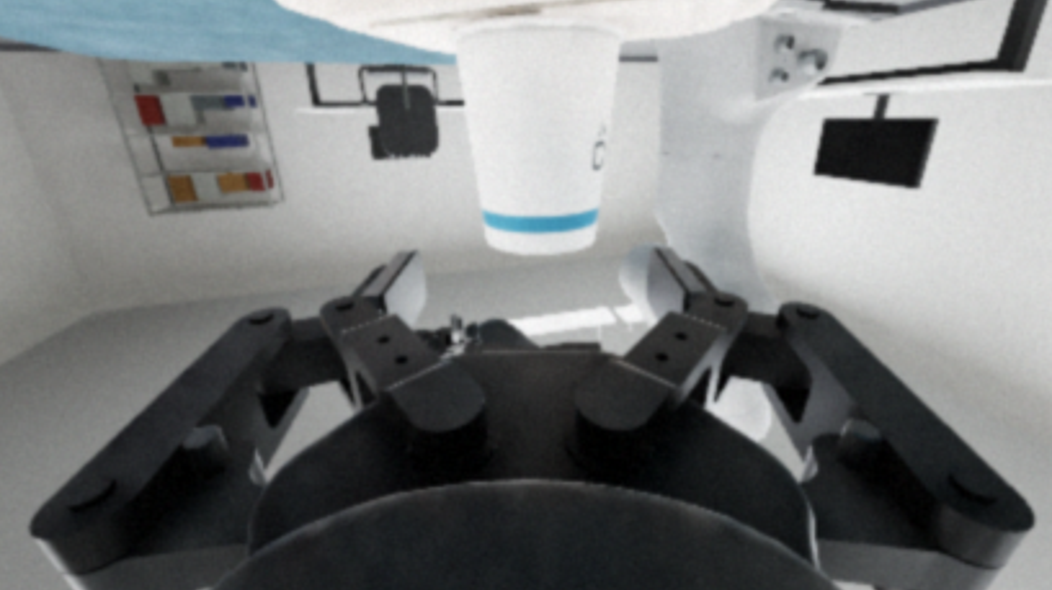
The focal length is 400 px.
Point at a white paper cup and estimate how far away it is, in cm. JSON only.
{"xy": [547, 202], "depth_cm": 15.7}
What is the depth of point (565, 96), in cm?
14.3
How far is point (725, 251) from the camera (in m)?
0.458
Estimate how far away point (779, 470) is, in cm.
6.1
